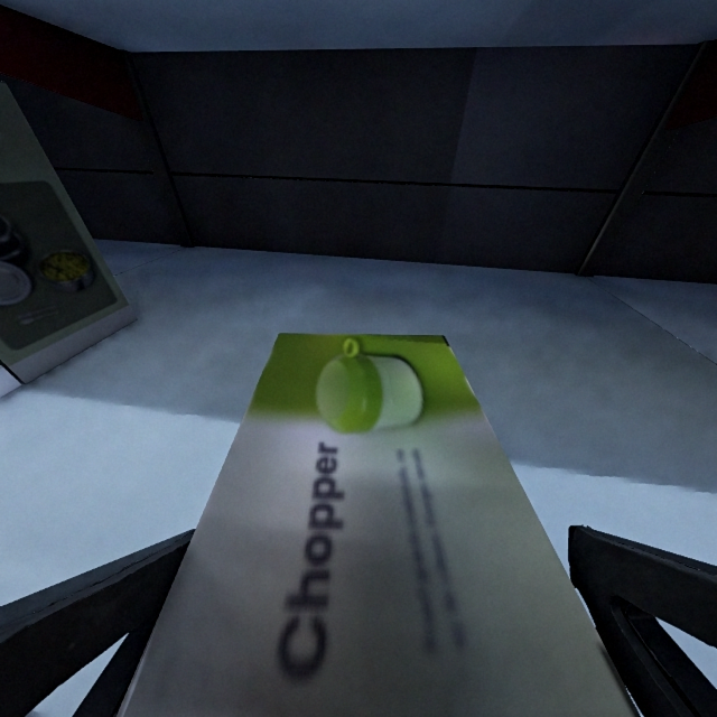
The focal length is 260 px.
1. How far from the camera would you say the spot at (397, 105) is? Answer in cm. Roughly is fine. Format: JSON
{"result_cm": 43}
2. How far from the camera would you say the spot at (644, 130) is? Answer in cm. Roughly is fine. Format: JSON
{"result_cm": 40}
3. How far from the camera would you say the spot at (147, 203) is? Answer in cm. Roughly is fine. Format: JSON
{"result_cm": 58}
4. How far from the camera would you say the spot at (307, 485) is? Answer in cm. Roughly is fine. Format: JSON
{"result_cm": 7}
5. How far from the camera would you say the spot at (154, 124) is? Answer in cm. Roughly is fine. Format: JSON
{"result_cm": 49}
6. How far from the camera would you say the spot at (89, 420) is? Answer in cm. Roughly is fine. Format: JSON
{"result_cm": 22}
